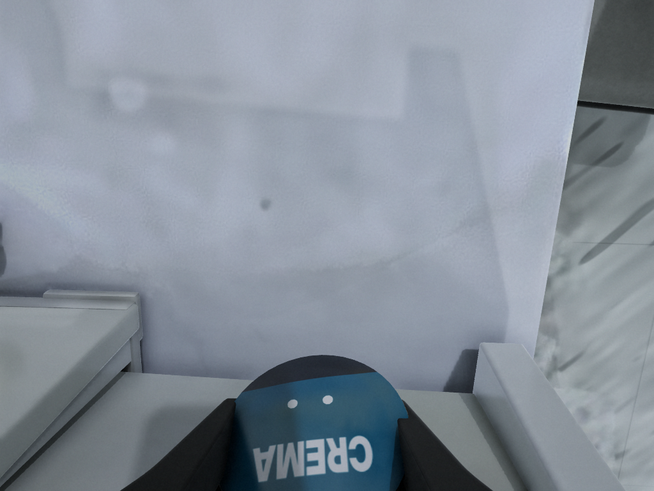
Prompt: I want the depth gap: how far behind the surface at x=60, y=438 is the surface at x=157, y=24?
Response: About 1.4 inches

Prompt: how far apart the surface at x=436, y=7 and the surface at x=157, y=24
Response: About 5.5 inches

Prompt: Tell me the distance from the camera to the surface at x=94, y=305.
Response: About 10.8 inches

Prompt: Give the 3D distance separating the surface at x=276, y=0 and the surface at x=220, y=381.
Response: About 7.9 inches

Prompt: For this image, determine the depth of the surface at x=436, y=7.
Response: About 9.4 inches

